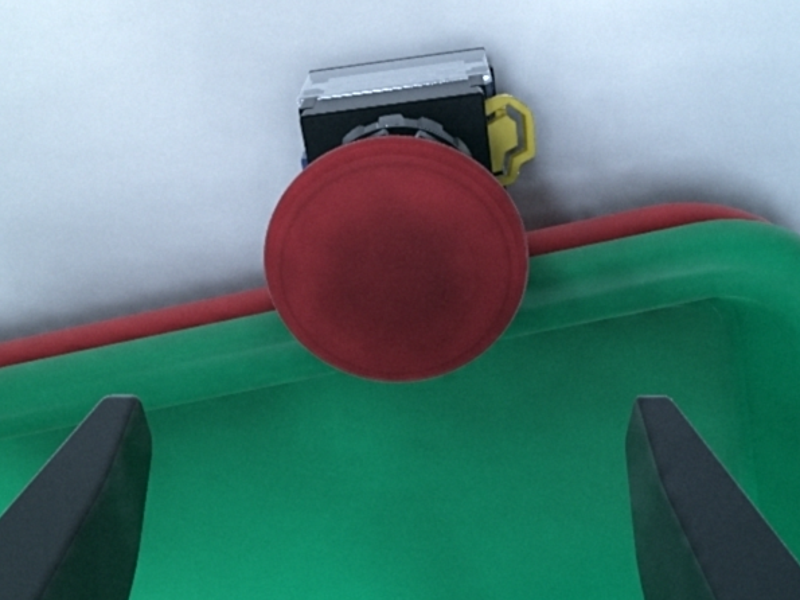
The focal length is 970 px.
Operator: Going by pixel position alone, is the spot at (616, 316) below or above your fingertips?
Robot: Above
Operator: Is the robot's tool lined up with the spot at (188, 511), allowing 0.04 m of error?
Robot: No
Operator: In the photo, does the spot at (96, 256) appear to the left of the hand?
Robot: Yes
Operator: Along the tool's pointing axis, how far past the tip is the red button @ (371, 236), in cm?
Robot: 2.3
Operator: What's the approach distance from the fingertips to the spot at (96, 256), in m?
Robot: 0.084
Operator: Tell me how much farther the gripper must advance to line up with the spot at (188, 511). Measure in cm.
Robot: 4.3
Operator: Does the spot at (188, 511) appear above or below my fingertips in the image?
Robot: Below
